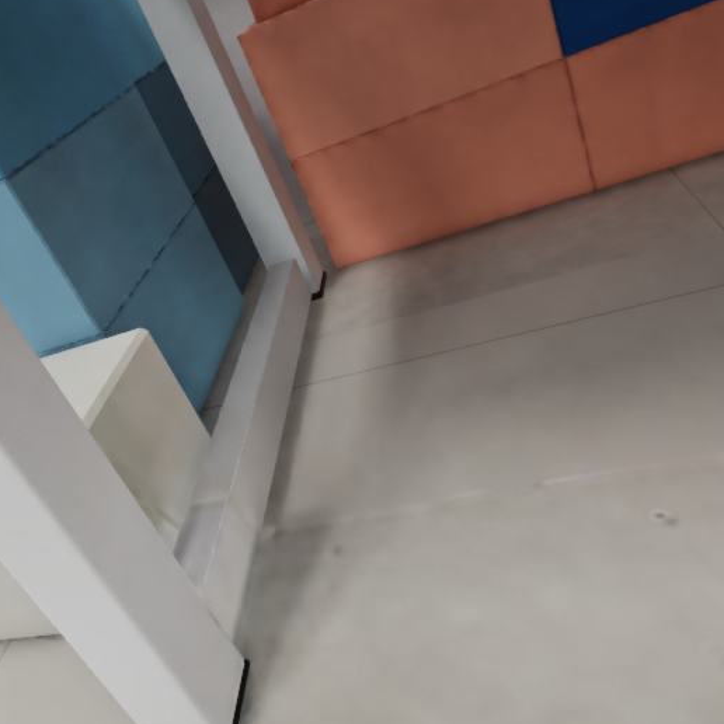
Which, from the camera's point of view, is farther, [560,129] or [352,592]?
[560,129]

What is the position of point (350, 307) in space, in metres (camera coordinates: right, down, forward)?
(-0.019, -0.061, 0.775)

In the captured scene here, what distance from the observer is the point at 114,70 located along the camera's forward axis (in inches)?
27.05

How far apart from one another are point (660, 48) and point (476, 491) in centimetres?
49.0

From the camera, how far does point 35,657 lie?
1.639 ft

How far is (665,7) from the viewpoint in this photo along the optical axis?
68.8 centimetres

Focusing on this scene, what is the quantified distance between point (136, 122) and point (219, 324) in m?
0.246

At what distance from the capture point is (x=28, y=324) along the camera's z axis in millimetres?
562

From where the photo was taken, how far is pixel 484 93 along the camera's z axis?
2.419ft

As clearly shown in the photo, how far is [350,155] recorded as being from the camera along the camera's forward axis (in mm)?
781

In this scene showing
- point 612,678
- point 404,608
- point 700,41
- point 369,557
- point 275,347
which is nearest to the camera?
point 612,678

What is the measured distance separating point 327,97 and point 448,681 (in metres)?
0.583

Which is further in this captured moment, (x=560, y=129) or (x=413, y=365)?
(x=560, y=129)

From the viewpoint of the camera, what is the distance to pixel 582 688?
374 mm

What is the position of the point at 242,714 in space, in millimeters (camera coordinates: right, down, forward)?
(-74, 206, 414)

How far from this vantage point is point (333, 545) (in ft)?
1.637

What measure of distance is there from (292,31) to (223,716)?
0.629 metres
